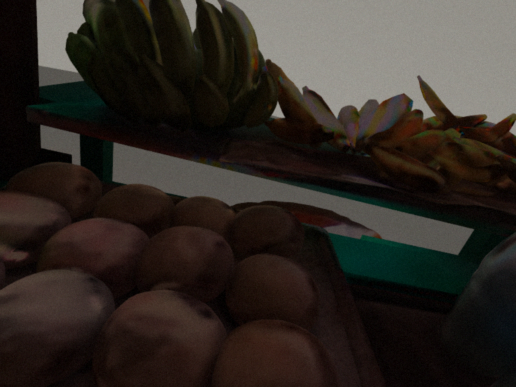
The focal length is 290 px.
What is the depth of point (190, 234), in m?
0.23
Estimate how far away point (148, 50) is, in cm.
28.6
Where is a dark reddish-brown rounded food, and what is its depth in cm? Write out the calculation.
Position in the image: (109, 261)
Edges: (51, 237), (136, 265)
Apparent span = √((136 - 51)² + (265 - 237)²) = 89 px
Actual span ≈ 6.5 cm
Depth = focal length × actual span / apparent span = 290 × 6.5 / 89 = 21.2 cm
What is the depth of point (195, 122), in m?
0.34
